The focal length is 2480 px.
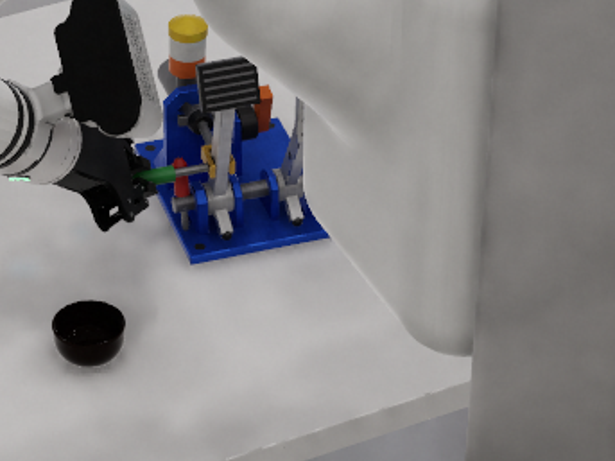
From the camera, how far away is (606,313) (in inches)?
45.64

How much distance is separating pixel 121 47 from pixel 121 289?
0.907ft

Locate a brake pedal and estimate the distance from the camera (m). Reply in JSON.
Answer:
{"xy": [216, 95], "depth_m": 1.711}

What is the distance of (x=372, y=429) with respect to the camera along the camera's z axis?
1.68 metres

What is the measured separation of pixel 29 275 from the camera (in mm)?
1782

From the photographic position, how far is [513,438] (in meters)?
1.29

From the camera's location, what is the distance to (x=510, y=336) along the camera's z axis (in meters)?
1.26

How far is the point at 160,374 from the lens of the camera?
5.565 ft

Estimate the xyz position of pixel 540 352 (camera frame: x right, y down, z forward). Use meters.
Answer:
(0.115, 0.061, 1.235)

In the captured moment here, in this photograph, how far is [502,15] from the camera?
46.42 inches

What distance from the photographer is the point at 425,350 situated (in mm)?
1720

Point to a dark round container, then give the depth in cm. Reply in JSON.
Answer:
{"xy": [86, 334], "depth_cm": 172.1}

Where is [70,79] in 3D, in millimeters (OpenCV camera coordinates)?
(-148, -94, 1553)
